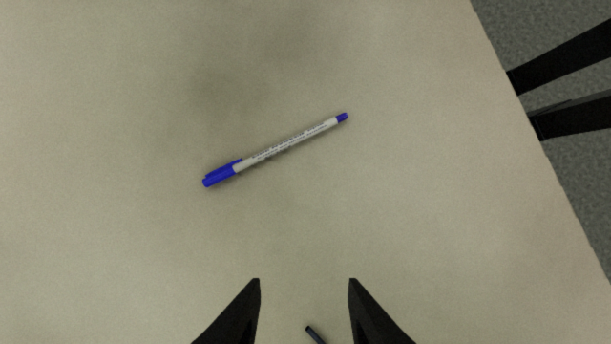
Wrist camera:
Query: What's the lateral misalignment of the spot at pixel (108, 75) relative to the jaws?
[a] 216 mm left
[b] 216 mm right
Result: [a] 216 mm left
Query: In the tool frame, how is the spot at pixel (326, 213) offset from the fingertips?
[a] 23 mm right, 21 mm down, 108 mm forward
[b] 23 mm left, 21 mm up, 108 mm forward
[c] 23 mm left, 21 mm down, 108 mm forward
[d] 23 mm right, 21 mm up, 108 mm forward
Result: [a] 23 mm right, 21 mm down, 108 mm forward
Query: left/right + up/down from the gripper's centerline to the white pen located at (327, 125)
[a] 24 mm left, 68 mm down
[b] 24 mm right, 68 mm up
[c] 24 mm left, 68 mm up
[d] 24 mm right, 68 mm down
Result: [b] 24 mm right, 68 mm up
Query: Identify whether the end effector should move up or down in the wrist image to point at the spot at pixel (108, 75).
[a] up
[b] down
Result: [a] up
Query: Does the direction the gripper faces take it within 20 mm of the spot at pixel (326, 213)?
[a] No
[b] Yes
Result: [a] No
